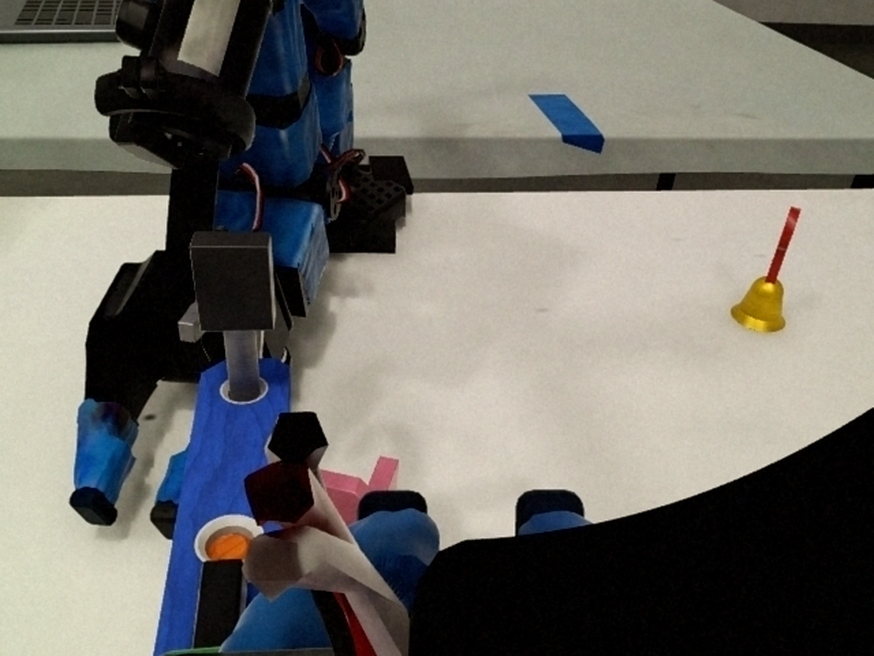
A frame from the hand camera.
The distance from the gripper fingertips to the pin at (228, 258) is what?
3.7 inches.
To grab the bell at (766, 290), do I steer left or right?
Right.
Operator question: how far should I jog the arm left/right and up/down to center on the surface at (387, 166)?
1.3 inches to the left, 3.2 inches up.
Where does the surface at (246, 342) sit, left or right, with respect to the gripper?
Left.
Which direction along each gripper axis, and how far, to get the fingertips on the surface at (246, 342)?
1.9 inches to the left, 0.7 inches up, 3.1 inches forward.
